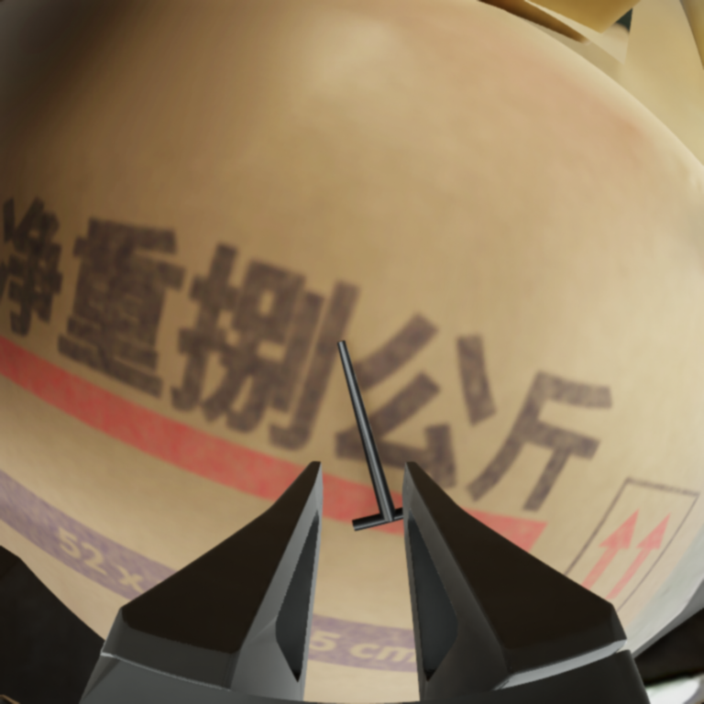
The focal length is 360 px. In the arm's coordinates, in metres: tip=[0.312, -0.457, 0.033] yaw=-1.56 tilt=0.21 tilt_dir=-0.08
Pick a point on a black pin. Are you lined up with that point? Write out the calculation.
Black pin: pixel (368, 447)
Going straight down, the gripper lands at: (361, 449)
Gap right in the image ≈ 0.003 m
Gap up in the image ≈ 0.003 m
Image right, in the arm's axes = (cos(yaw), sin(yaw)) = (cos(-1.56), sin(-1.56)) = (0.011, -1.000)
Image up, in the arm's axes = (-sin(yaw), cos(yaw)) = (1.000, 0.011)
Move = gap right × image right + gap up × image up = 0.003 × (0.011, -1.000) + 0.003 × (1.000, 0.011) = (0.003, -0.003) m
Target = tip + move = (0.312, -0.457) + (0.003, -0.003) = (0.315, -0.460) m
Length of the move = √(0.003² + (-0.003)²) = 0.004 m
Lined up (within 0.02 m)? 0.004 < 0.02, so yes
